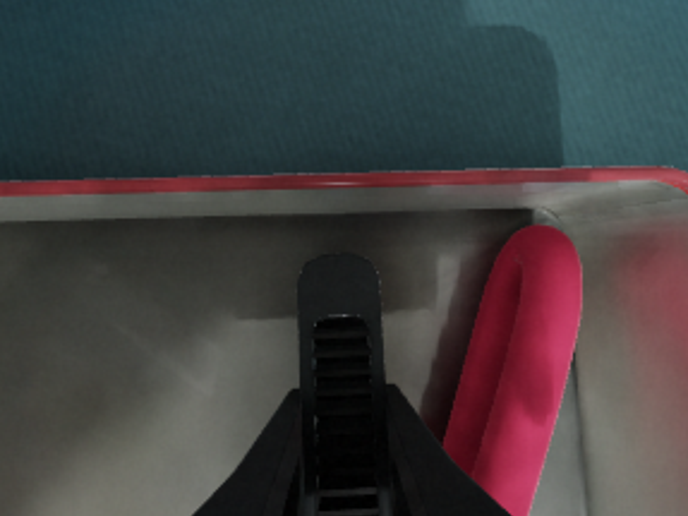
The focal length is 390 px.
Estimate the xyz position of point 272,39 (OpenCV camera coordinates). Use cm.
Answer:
(-2.5, -7.9, 13.0)

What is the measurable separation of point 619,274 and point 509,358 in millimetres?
39

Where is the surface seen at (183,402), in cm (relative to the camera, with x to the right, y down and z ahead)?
(-5.1, 4.4, 13.4)

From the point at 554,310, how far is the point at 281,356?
3.26 inches

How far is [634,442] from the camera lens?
0.354 feet

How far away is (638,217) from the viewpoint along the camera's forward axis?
0.095m

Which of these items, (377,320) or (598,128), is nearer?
(377,320)

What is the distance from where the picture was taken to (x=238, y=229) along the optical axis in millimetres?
131

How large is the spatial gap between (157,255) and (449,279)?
0.322 feet

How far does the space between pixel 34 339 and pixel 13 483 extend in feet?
0.146

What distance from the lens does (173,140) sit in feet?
0.432

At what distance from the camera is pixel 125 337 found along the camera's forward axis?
0.133 meters

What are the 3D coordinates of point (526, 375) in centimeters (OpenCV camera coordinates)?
(4.5, 2.7, 9.9)

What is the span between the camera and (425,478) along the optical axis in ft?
0.214

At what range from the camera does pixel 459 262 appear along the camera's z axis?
0.132m

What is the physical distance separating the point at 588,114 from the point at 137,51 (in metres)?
0.160

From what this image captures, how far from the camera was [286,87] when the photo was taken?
0.429 ft

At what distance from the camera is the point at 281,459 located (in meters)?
0.073

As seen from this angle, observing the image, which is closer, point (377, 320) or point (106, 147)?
point (377, 320)

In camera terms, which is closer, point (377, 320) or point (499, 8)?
point (377, 320)
